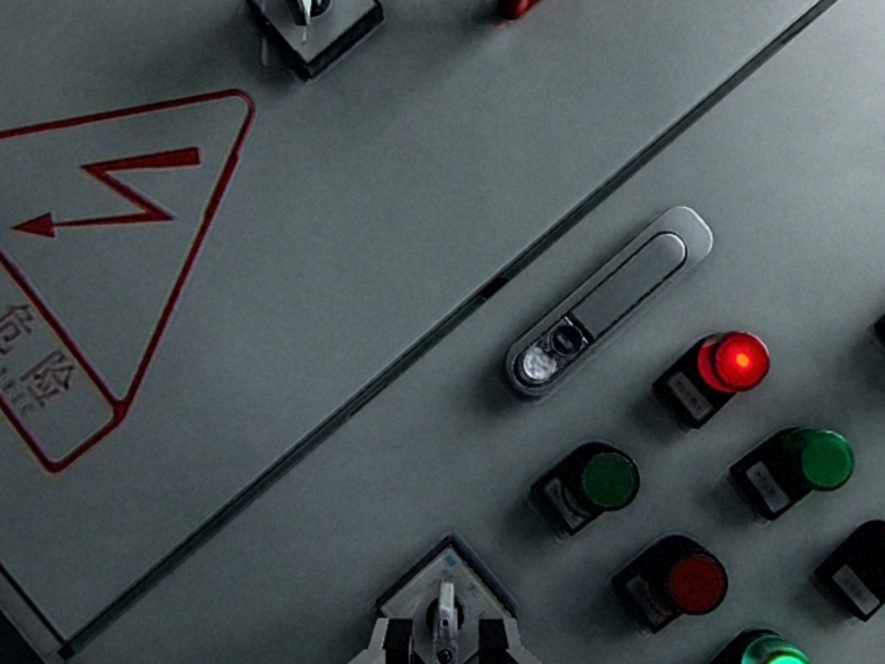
Relative to the TCP, is pixel [106, 506] off to the right? Reply YES or NO.
NO
wrist cam: pixel [106, 506] above or below the jaws' center line, how far
[millimetres]
up 40
how far do the fingers have to go forward to get to pixel [106, 506]
[millimetres]
26
Could you work out how far sideways the hand needs to shift to line up with pixel [307, 593], in millimetres?
left 68
